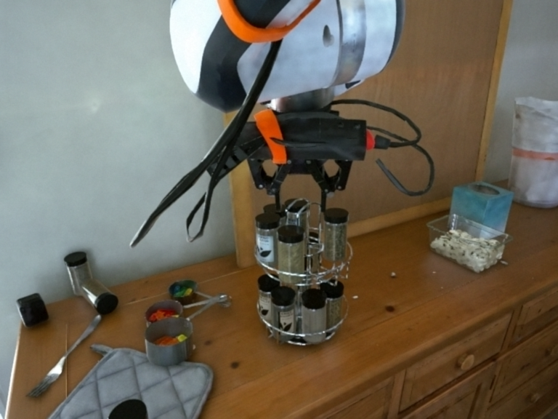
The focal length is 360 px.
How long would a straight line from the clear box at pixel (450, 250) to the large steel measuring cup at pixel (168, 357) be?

714 millimetres

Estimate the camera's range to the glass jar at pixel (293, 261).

576 millimetres

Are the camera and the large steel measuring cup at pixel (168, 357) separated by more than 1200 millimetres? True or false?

False

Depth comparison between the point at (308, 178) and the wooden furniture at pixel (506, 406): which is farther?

The wooden furniture at pixel (506, 406)

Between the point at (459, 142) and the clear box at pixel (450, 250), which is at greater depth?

The point at (459, 142)

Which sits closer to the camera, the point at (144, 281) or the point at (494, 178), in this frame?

The point at (144, 281)

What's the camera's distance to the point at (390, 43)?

274 millimetres

